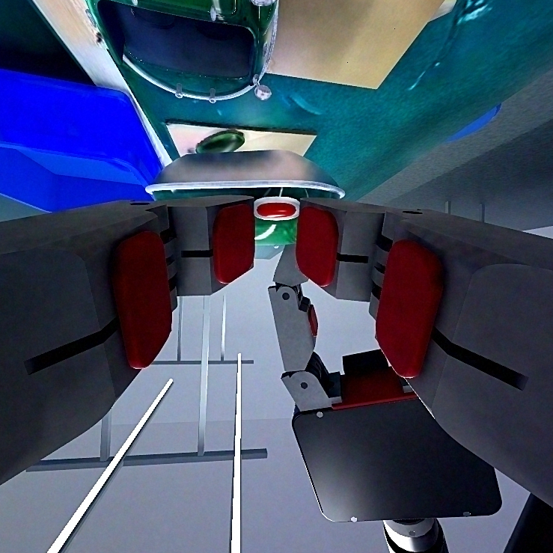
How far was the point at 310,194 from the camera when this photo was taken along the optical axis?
0.15m

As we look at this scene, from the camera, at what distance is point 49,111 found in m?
0.32

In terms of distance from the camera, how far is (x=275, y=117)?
0.39 meters

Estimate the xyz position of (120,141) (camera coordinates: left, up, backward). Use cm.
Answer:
(19.3, 16.7, -33.9)

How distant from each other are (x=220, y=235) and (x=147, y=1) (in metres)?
0.18

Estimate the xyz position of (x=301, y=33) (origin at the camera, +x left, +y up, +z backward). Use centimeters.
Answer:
(-2.3, 22.5, -25.2)

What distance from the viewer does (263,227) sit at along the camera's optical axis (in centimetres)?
15.8

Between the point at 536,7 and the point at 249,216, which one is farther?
the point at 536,7

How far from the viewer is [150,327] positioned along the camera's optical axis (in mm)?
66

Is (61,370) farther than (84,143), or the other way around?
(84,143)

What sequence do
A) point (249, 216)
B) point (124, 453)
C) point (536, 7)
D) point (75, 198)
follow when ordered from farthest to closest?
point (124, 453) > point (75, 198) > point (536, 7) > point (249, 216)

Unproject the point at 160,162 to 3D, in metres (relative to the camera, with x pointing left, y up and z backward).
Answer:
(0.236, 0.233, -0.557)

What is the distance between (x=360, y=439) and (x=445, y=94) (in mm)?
395

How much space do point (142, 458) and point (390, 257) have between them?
1.71 metres

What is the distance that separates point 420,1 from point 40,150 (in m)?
0.40

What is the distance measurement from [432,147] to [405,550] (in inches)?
20.89

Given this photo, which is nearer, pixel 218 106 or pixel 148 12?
pixel 148 12

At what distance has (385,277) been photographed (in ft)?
0.24

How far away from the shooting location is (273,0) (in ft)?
0.56

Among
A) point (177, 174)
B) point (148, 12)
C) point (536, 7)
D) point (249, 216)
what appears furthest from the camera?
point (536, 7)

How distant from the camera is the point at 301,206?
12.7 cm

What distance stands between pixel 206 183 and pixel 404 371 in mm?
129

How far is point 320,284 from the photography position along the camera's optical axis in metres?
0.11
